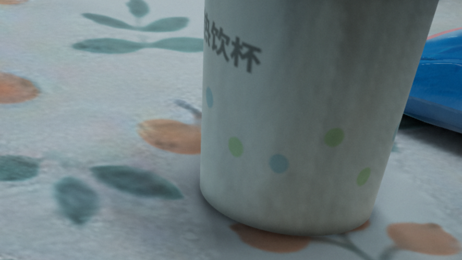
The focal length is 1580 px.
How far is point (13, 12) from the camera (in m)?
0.575
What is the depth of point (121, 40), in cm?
56.3
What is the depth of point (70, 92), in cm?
51.6
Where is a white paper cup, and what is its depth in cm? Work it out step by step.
Location: (311, 127)
Edge pixels: (202, 88), (408, 94)
Span in the image = √((408 - 202)² + (94 - 88)²) = 206 px
Actual span ≈ 5.7 cm
Depth = focal length × actual span / span in the image = 1580 × 5.7 / 206 = 43.7 cm
